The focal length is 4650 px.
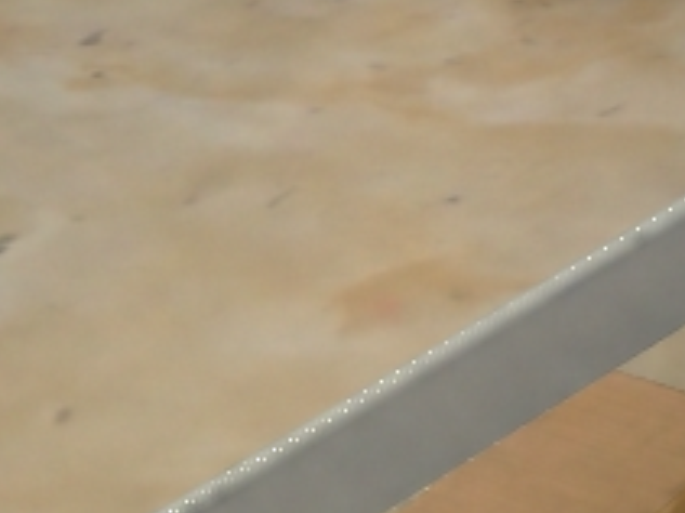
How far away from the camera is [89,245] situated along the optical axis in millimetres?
606

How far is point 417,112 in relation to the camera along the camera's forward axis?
0.63m

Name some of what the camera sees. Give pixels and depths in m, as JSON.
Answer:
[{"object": "white dish rack", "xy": [368, 472], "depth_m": 0.342}]

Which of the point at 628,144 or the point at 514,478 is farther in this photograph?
the point at 628,144

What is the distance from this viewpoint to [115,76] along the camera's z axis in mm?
646

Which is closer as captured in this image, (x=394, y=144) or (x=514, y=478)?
(x=514, y=478)

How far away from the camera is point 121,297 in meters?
0.59

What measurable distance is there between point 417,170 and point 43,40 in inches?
2.78

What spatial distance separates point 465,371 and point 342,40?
0.30 m

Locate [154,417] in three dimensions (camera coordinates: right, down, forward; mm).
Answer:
(-23, 20, 568)

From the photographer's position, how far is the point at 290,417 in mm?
564

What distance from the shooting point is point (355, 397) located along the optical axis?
0.34 meters

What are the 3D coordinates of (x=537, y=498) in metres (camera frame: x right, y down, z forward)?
(0.022, 0.027, 0.515)

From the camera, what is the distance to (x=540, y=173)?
609 mm

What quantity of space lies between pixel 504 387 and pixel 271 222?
10.11 inches

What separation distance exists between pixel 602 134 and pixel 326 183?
37 millimetres

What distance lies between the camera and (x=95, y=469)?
559mm
